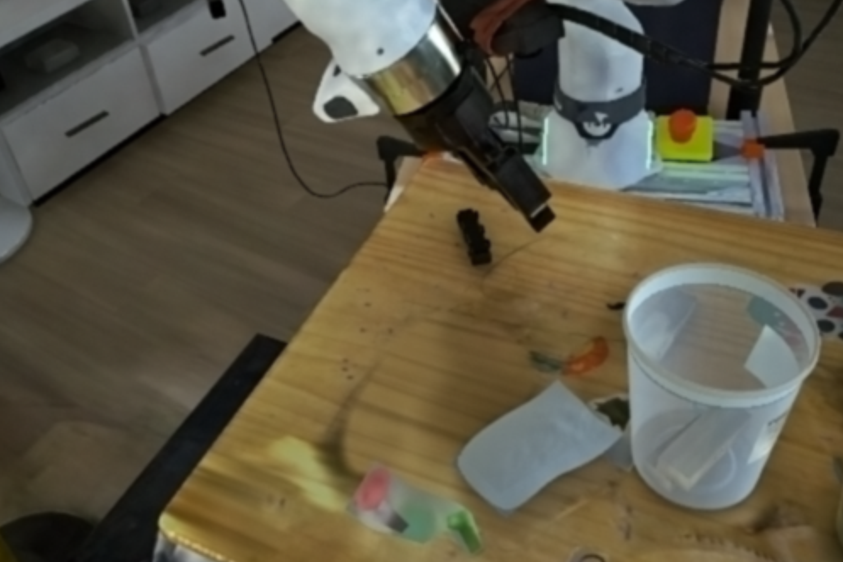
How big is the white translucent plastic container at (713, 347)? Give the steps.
Physical size ≈ 16.3 cm
Edge pixels: (646, 481), (751, 272)
Size in pixels = √((751 - 646)² + (481 - 272)²) = 234 px
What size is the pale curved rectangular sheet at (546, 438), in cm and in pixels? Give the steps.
Physical size ≈ 10.6 cm
Edge pixels: (473, 487), (588, 410)
Size in pixels = √((588 - 473)² + (487 - 410)²) = 138 px
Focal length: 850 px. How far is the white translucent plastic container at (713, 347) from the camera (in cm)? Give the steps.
Depth = focal length · physical size / size in pixels = 850 · 16.3 / 234 = 59.2 cm
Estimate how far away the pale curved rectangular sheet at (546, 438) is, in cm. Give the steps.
Depth = focal length · physical size / size in pixels = 850 · 10.6 / 138 = 65.3 cm
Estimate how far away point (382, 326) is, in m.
0.757
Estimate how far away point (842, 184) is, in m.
2.282
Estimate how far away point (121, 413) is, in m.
1.955
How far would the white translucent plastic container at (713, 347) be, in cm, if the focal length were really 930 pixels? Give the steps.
Depth = focal length · physical size / size in pixels = 930 · 16.3 / 234 = 64.8 cm
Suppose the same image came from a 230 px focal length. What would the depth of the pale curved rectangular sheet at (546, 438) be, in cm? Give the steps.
Depth = focal length · physical size / size in pixels = 230 · 10.6 / 138 = 17.7 cm
